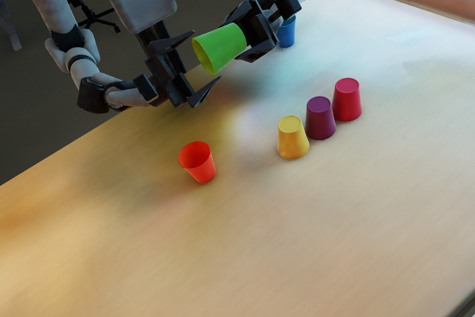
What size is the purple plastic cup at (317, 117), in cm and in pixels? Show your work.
Actual size ≈ 10.3 cm
Edges: (313, 97), (322, 139)
Size in pixels = √((322 − 313)² + (139 − 97)²) = 43 px
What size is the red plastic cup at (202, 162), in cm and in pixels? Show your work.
Actual size ≈ 10.0 cm
Edges: (185, 145), (215, 175)
Size in pixels = √((215 − 185)² + (175 − 145)²) = 42 px
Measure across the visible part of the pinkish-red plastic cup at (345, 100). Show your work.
Actual size ≈ 10.3 cm
Edges: (343, 78), (348, 121)
Size in pixels = √((348 − 343)² + (121 − 78)²) = 43 px
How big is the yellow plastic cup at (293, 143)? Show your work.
Actual size ≈ 10.2 cm
Edges: (293, 115), (293, 159)
Size in pixels = 159 − 115 = 44 px
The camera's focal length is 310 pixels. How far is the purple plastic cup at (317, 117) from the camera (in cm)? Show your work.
Depth = focal length × actual size / size in pixels = 310 × 10.3 / 43 = 74.3 cm
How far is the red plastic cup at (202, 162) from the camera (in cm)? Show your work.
Depth = focal length × actual size / size in pixels = 310 × 10.0 / 42 = 73.8 cm
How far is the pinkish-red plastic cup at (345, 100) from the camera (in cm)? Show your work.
Depth = focal length × actual size / size in pixels = 310 × 10.3 / 43 = 74.3 cm
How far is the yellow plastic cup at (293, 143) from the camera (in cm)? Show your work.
Depth = focal length × actual size / size in pixels = 310 × 10.2 / 44 = 71.9 cm
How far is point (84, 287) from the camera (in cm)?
65.0
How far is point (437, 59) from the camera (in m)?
0.80
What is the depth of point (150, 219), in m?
0.71
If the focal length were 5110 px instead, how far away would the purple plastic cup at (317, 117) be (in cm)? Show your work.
Depth = focal length × actual size / size in pixels = 5110 × 10.3 / 43 = 1224.0 cm
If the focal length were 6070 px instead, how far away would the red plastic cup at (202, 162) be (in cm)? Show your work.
Depth = focal length × actual size / size in pixels = 6070 × 10.0 / 42 = 1445.2 cm
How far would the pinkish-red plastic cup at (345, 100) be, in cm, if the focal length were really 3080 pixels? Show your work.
Depth = focal length × actual size / size in pixels = 3080 × 10.3 / 43 = 737.8 cm
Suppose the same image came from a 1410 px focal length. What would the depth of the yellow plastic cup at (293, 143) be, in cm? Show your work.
Depth = focal length × actual size / size in pixels = 1410 × 10.2 / 44 = 326.9 cm
